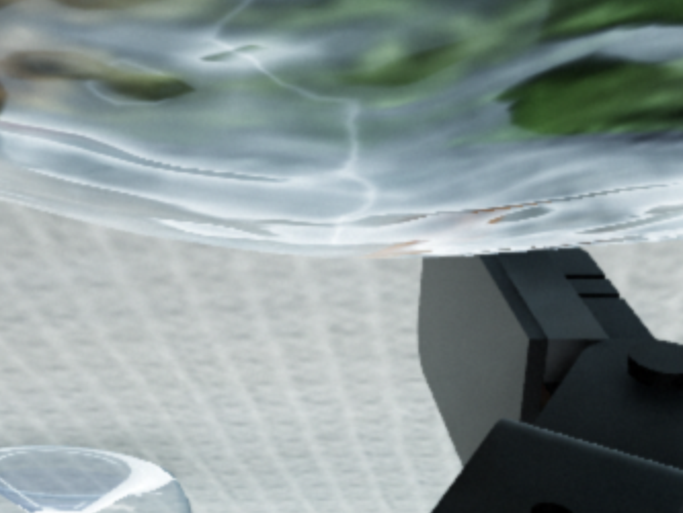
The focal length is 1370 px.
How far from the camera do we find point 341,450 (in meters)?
0.27

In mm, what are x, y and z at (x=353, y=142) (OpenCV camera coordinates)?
(1, -6, 78)

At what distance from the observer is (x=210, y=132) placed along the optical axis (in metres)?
0.08

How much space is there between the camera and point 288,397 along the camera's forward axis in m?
0.24

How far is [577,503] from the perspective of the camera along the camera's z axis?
8.7cm

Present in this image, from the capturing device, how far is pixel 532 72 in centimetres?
7.5

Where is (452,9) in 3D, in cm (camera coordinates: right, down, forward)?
(0.5, -1.2, 6.6)

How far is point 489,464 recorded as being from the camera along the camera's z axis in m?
0.09

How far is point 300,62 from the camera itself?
7.0cm

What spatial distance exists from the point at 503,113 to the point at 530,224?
2.8 centimetres

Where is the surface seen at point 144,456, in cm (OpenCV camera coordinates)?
(-3.9, 3.9, 27.1)

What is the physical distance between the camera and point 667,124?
0.282 ft

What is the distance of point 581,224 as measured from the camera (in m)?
0.11
